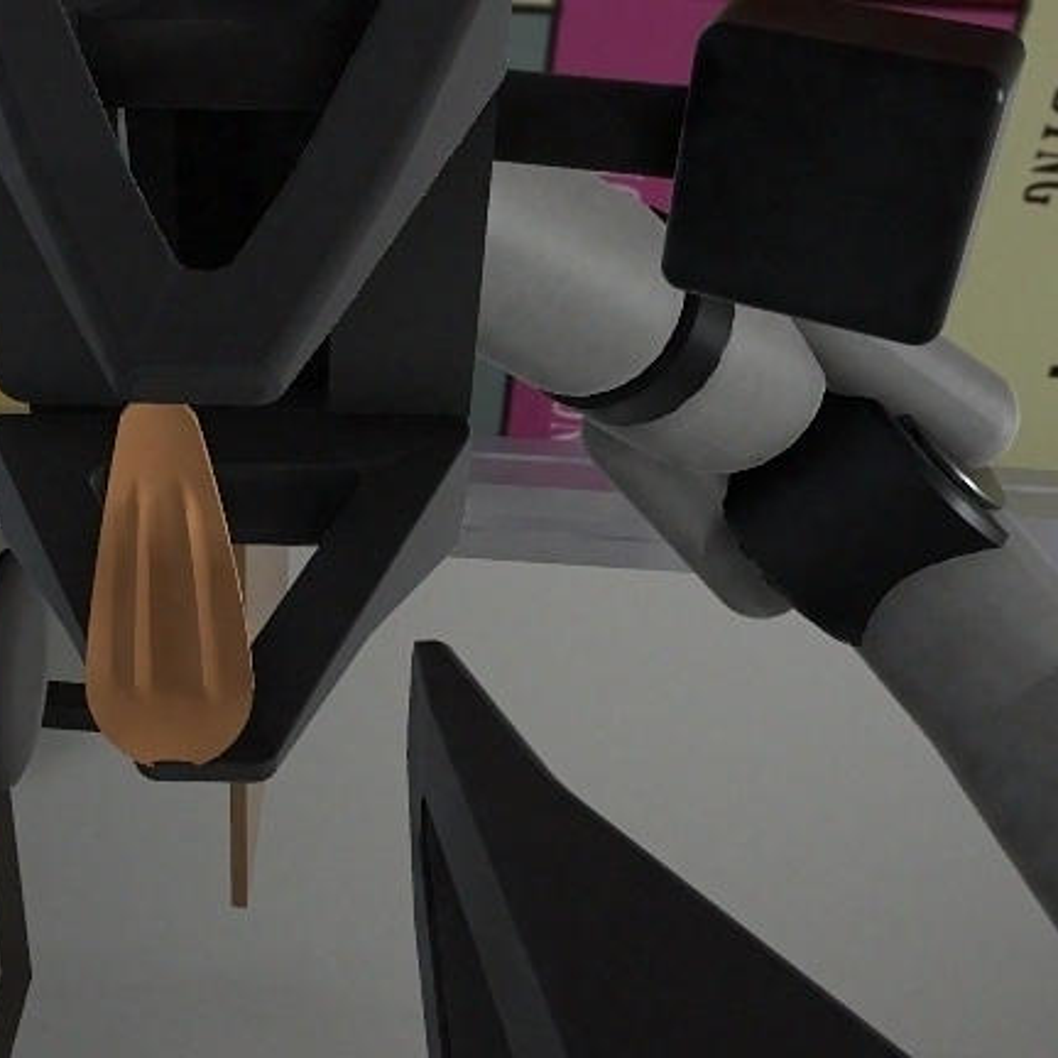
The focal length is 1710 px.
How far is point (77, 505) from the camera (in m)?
0.22
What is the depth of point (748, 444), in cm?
53.8
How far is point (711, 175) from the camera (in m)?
0.25
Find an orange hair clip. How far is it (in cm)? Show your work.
Pixel: (180, 623)
Endpoints: (93, 584), (240, 584)
Apparent size = 240 - 93 = 147 px
Physical size ≈ 1.5 cm
Distance = focal length * physical size / apparent size = 1710 * 1.5 / 147 = 17.4 cm
